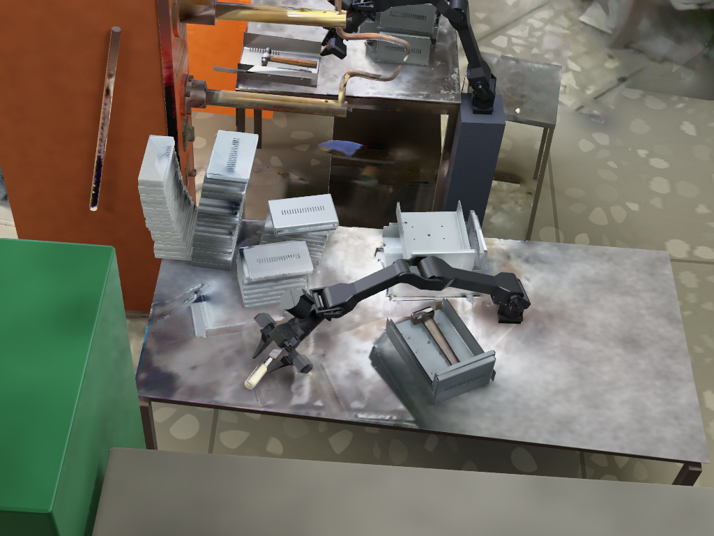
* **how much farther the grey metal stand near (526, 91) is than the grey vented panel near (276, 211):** 3.2 feet
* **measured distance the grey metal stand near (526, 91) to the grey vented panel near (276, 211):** 4.4 feet
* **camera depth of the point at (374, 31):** 11.7 feet
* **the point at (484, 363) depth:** 8.9 feet
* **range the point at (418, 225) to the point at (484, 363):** 1.7 feet
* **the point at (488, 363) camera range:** 8.9 feet
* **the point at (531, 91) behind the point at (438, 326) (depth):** 3.2 feet
